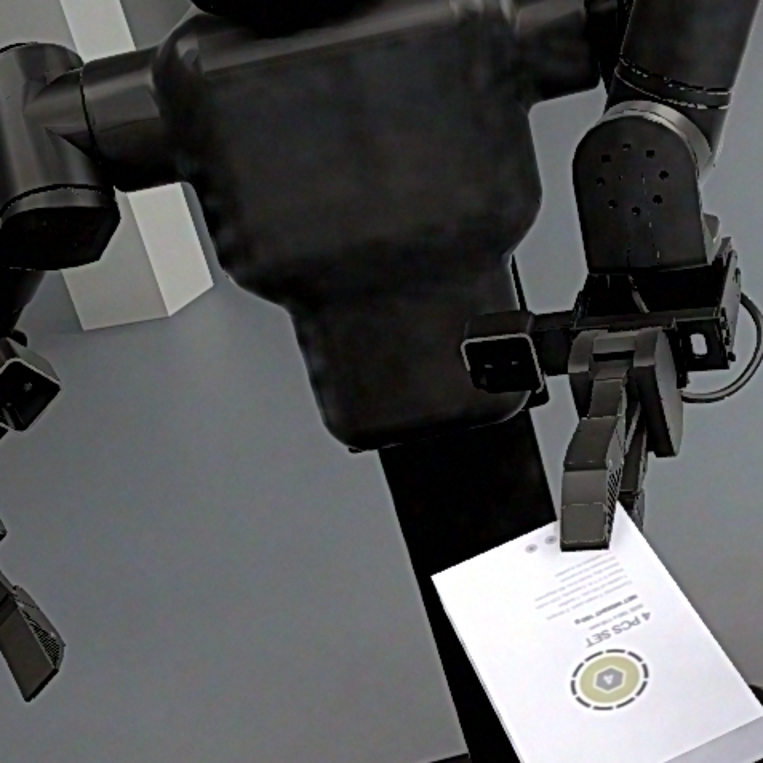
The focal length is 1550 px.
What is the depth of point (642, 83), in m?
0.940
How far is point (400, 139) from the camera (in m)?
1.137
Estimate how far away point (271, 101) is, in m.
1.116
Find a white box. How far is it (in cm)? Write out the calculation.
Position in the image: (592, 651)
Edge pixels: (499, 716), (698, 616)
Size in the image = √((698 - 499)² + (716 - 616)²) = 223 px
Real size ≈ 11.4 cm
Distance from the camera = focal length · real size / size in the image = 1550 · 11.4 / 223 = 79.2 cm
